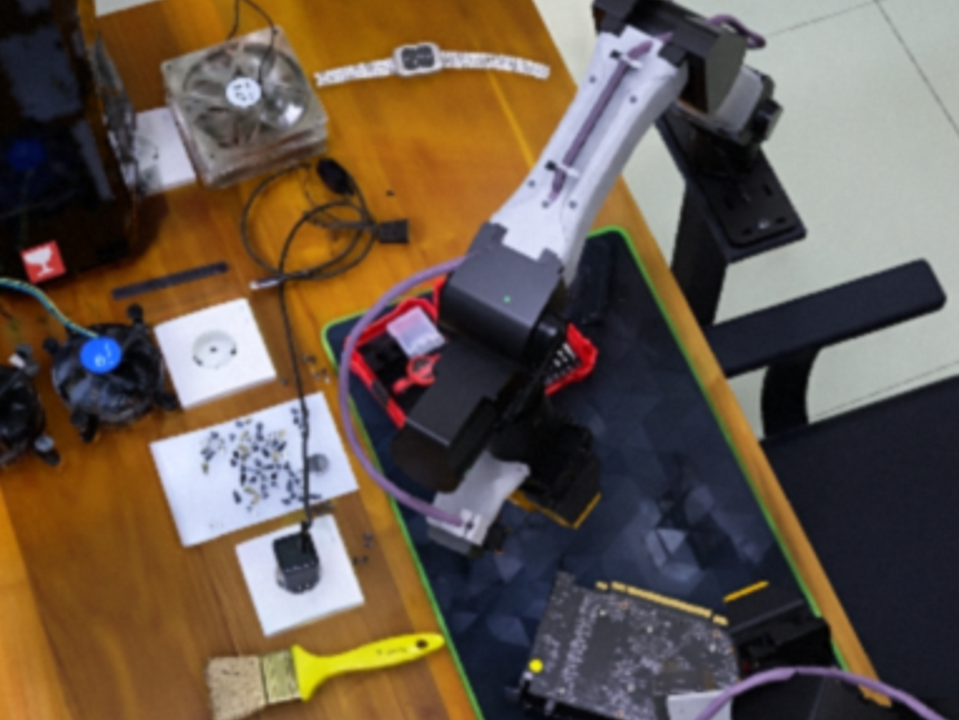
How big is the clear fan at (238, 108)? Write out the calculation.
Real size ≈ 12.8 cm
Opposite edges: (179, 130), (311, 83)
Size in pixels = √((311 - 179)² + (130 - 83)²) = 140 px
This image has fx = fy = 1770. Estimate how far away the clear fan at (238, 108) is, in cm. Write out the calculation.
Depth = focal length · real size / size in pixels = 1770 · 12.8 / 140 = 161.8 cm
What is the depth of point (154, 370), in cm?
152.6
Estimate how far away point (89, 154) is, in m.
1.43
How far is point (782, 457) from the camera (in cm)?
183.7
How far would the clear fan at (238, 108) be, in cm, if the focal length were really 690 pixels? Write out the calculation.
Depth = focal length · real size / size in pixels = 690 · 12.8 / 140 = 63.1 cm
